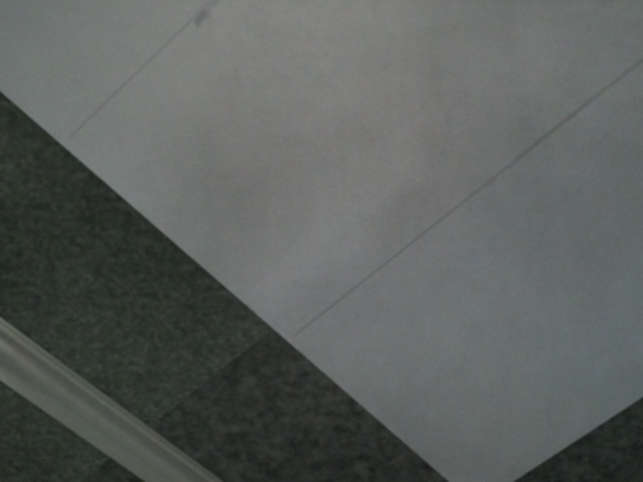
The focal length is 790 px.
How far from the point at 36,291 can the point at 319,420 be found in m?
0.39

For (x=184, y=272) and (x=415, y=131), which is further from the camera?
(x=184, y=272)

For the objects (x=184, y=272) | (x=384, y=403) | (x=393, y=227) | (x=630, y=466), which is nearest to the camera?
(x=393, y=227)

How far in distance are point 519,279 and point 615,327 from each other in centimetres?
4.1

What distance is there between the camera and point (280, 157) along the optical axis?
236 mm

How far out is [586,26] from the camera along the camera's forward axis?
221 mm

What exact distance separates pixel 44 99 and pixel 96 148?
0.02 meters

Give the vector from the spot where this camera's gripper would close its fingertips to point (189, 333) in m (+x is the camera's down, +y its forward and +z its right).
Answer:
(0.103, 0.902, -0.158)

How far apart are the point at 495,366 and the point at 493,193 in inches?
2.60

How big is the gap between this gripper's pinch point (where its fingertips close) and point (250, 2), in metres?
0.16

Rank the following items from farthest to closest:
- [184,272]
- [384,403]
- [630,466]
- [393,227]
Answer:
[630,466] > [184,272] > [384,403] > [393,227]

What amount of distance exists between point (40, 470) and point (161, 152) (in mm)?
962

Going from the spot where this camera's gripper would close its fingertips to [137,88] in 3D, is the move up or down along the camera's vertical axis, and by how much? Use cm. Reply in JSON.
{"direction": "up", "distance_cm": 5.5}

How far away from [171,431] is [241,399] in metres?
0.11

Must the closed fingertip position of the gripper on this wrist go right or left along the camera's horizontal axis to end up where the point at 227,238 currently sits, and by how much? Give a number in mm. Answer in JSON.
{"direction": "left", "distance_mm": 25}

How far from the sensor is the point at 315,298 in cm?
25.9

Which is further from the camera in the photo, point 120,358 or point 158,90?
point 120,358

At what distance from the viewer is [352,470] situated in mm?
1094

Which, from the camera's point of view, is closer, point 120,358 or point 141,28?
point 141,28

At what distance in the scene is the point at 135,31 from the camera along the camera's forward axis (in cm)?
21.7

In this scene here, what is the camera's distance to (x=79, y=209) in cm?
89.7

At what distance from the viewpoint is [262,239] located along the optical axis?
0.814 ft

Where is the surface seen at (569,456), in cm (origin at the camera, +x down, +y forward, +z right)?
(30.1, 109.8, 34.6)

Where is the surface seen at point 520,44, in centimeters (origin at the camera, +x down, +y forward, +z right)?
(-5.5, 22.2, 5.6)

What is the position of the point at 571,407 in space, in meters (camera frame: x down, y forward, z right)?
(0.060, 0.284, 0.090)

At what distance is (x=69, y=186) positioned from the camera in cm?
88.3

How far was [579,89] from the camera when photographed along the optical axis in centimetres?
22.9
